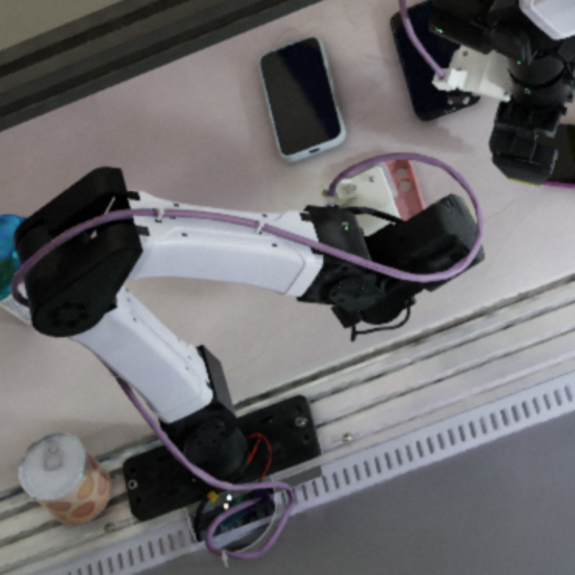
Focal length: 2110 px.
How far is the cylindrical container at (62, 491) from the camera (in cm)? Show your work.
True span ≈ 9.6 cm
Edges: (31, 445), (99, 513)
Span in pixels = √((99 - 31)² + (513 - 445)²) = 96 px
Distance from the camera = focal length · true span / span in pixels = 2110 · 9.6 / 96 = 211.0 cm
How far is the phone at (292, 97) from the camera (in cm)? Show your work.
True span ≈ 7.0 cm
Edges: (269, 104), (330, 88)
Span in pixels = √((330 - 269)² + (104 - 88)²) = 63 px
Distance from the camera = focal length · true span / span in pixels = 2110 · 7.0 / 63 = 234.4 cm
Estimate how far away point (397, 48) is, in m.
2.294
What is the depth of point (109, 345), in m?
1.858
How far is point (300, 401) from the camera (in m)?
2.105
